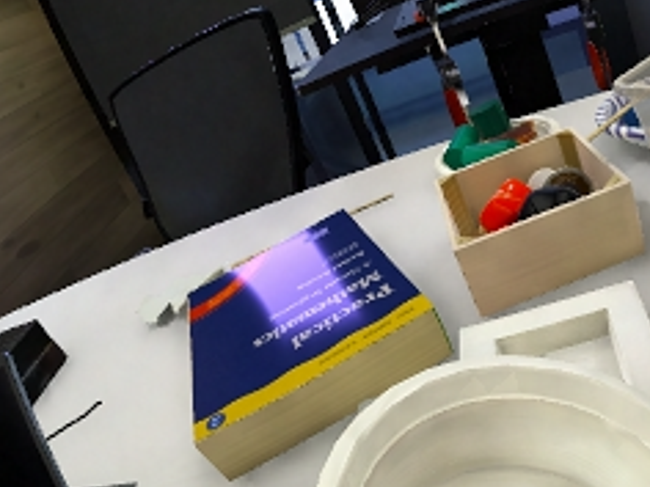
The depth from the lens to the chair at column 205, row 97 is 1.075 metres.
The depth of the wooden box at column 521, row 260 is 0.374 metres.
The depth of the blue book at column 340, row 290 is 0.442 metres.
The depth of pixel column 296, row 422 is 0.371 metres.
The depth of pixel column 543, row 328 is 0.318 metres.
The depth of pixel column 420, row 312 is 0.365 metres.
